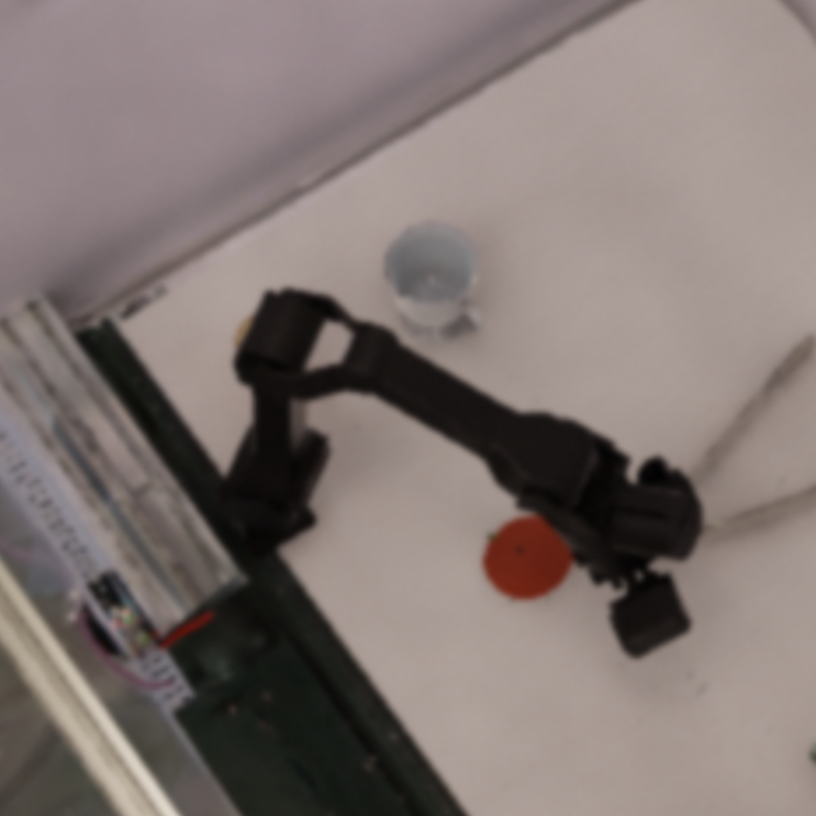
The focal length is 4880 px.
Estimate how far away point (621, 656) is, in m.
4.337
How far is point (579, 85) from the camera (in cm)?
462.3
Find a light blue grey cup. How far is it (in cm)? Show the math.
Pixel: (429, 264)
Edges: (390, 287), (475, 277)
Apparent span = √((475 - 390)² + (287 - 277)²) = 86 px
True span ≈ 7.8 cm
Depth = focal length · true span / apparent span = 4880 · 7.8 / 86 = 442.6 cm
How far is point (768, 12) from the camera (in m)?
4.669
